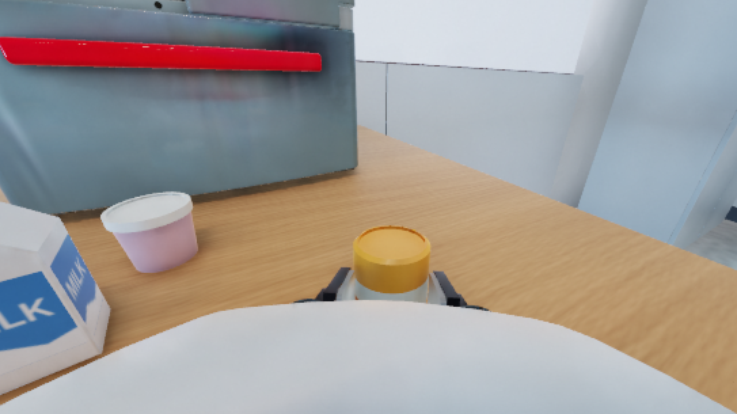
Question: What's the distance to the spot at (648, 86) from the camera position? [centimetres]
Answer: 114.8 centimetres

Question: Depth of the spot at (273, 11) from the viewer? [centimetres]
Answer: 30.0 centimetres

Question: How far is the spot at (308, 12) from me, looking through this camera? [centimetres]
Answer: 31.5 centimetres

Question: Estimate depth: the spot at (657, 103). [centimetres]
Answer: 113.2 centimetres

